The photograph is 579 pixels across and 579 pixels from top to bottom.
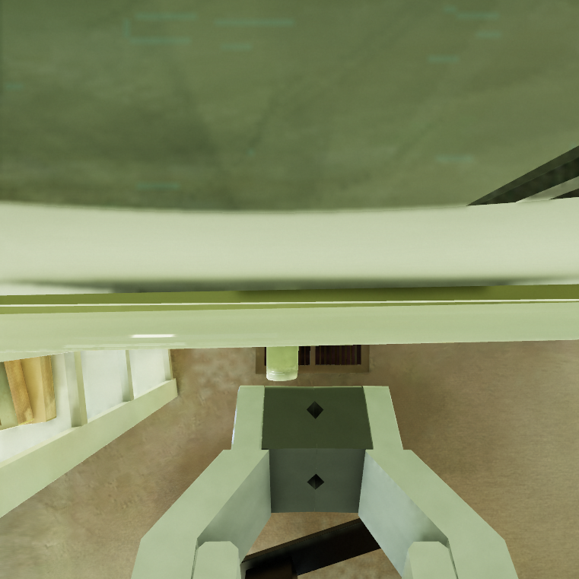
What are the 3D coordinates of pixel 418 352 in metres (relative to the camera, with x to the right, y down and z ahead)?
(0.319, 0.156, 1.316)

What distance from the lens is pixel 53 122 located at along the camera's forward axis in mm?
335

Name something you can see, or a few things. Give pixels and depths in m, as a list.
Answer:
- thick book (34,370): 0.677 m

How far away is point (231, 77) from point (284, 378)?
20.3 cm

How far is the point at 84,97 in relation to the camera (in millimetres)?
296

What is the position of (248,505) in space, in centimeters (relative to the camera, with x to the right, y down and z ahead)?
(-0.7, 3.5, 8.7)

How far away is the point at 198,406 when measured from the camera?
4.279 feet

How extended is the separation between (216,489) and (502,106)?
306 millimetres

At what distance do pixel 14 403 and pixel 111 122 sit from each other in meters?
0.442

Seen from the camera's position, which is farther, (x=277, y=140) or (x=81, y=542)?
(x=81, y=542)

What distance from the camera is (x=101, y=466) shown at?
4.255ft

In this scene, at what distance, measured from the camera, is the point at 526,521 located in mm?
1308

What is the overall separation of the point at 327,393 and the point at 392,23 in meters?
0.182

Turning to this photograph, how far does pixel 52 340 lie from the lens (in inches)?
2.56

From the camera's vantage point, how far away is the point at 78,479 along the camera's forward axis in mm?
1295

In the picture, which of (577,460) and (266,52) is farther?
(577,460)

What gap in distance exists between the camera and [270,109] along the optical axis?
0.318 meters

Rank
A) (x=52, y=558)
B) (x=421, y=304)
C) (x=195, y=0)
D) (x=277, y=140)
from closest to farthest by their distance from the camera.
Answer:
(x=421, y=304) < (x=195, y=0) < (x=277, y=140) < (x=52, y=558)
